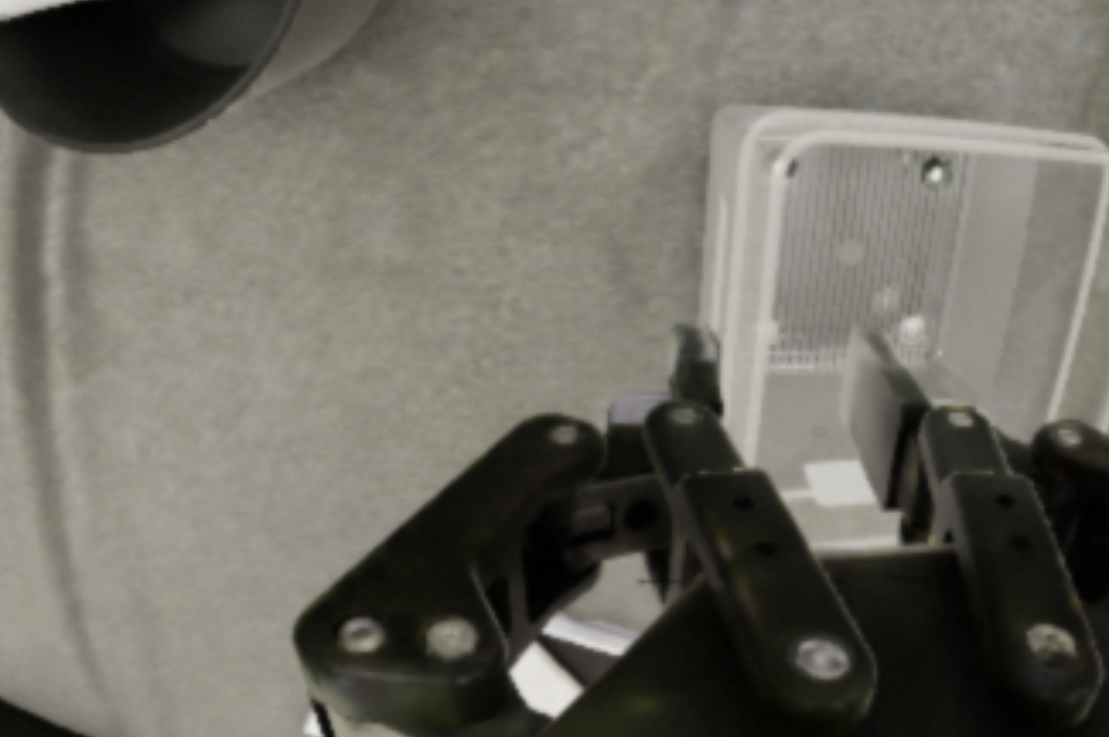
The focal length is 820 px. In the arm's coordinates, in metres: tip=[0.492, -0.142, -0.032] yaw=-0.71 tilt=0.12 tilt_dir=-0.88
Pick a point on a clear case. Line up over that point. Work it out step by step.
Clear case: pixel (735, 213)
Where the gripper would land: (754, 335)
Error right in the image: about -0.007 m
Error up in the image: about 0.028 m
Image right, in the arm's axes = (cos(yaw), sin(yaw)) = (cos(-0.71), sin(-0.71)) = (0.758, -0.652)
Image up, in the arm's axes = (-sin(yaw), cos(yaw)) = (0.652, 0.758)
Move = error right * image right + error up * image up = -0.007 * (0.758, -0.652) + 0.028 * (0.652, 0.758) = (0.013, 0.026) m
Goal = tip + move = (0.492, -0.142) + (0.013, 0.026) = (0.505, -0.116) m
Length of the move = sqrt(0.013^2 + 0.026^2) = 0.029 m
Already lined up (within 0.02 m)? 0.029 >= 0.02, so no
